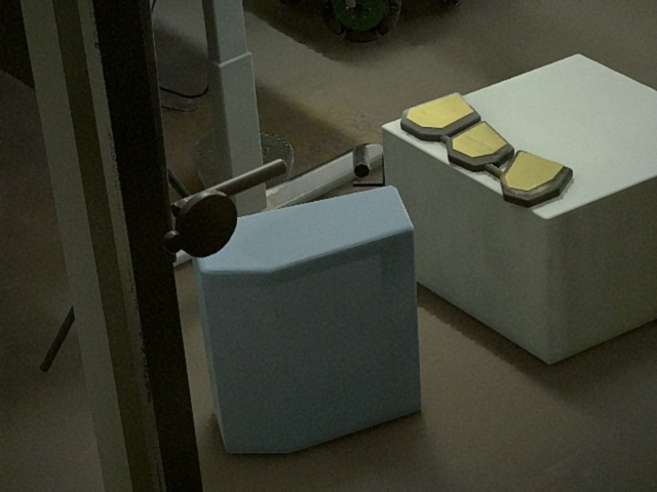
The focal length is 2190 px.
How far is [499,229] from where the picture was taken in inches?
154.00

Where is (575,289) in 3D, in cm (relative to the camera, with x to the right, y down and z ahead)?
(44.0, 7.8, 390.0)

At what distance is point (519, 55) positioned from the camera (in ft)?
16.21

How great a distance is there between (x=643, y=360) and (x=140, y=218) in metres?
1.52

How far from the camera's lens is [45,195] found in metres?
4.59

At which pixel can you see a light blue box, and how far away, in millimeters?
(339, 278), 3647 millimeters

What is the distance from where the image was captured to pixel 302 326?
3666 millimetres

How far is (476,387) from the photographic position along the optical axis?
3919 mm

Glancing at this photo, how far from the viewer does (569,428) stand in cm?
380.1

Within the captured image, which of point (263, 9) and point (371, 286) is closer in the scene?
point (371, 286)

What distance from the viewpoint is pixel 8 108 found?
4913 millimetres

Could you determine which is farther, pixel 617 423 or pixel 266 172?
pixel 617 423

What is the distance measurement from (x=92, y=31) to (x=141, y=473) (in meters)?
0.58

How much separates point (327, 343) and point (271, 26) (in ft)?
5.26

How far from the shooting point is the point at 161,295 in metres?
2.75

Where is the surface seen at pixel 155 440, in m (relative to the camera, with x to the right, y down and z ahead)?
(-0.225, 0.253, 2.846)

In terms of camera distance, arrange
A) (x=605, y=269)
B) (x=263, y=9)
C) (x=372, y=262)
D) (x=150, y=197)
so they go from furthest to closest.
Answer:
(x=263, y=9) → (x=605, y=269) → (x=372, y=262) → (x=150, y=197)

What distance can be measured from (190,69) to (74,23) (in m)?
2.61
